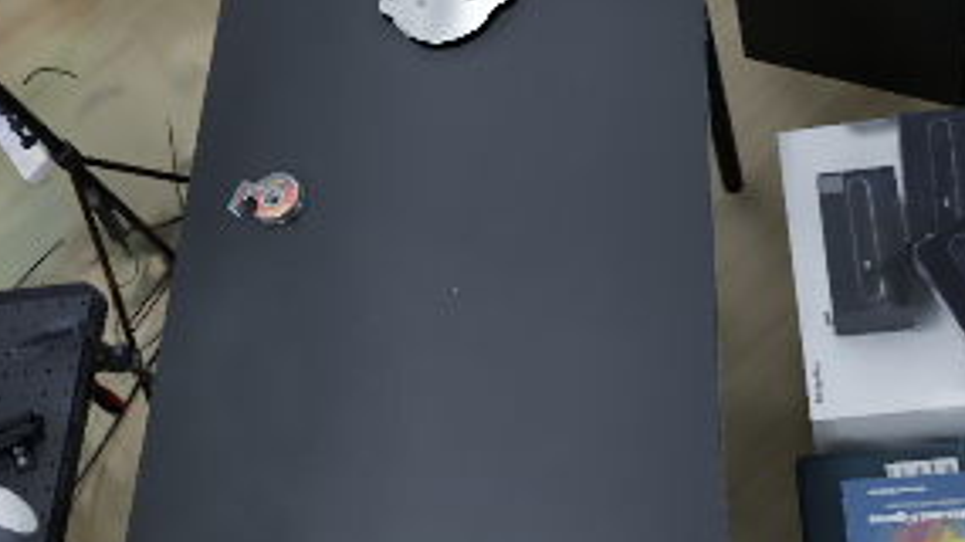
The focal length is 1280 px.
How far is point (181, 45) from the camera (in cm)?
283.5
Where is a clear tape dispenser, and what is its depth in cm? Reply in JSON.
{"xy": [269, 211], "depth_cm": 163.4}
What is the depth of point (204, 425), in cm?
152.7
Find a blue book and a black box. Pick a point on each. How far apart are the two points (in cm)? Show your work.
Blue book: pixel (959, 536), depth ≈ 152.1 cm
Black box: pixel (868, 204), depth ≈ 163.3 cm
Gap across the image ≈ 40.6 cm
Depth gap = 163.3 - 152.1 = 11.2 cm
Total distance = sqrt(gap across the image^2 + depth gap^2) = sqrt(40.6^2 + 11.2^2) = 42.1 cm
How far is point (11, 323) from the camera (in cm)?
161.2
